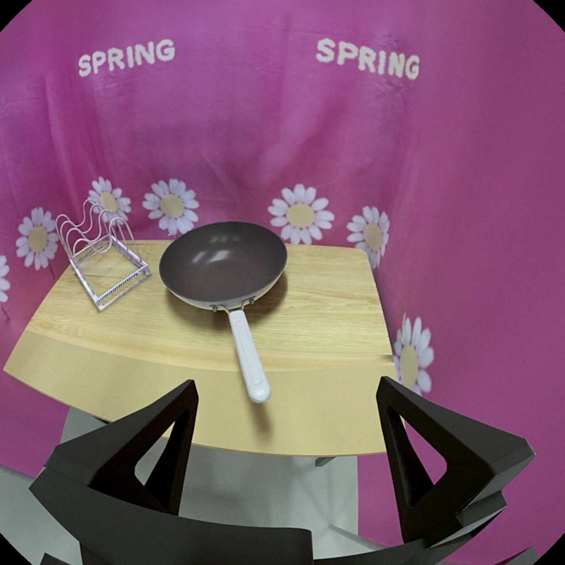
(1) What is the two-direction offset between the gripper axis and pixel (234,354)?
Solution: 4.0 inches left, then 9.4 inches down
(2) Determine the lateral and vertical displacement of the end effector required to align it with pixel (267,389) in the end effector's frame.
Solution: 0.9 inches left, then 6.4 inches down
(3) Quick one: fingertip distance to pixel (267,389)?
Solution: 9.2 inches
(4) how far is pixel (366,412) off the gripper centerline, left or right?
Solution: 6.1 inches right
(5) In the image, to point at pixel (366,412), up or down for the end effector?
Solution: down
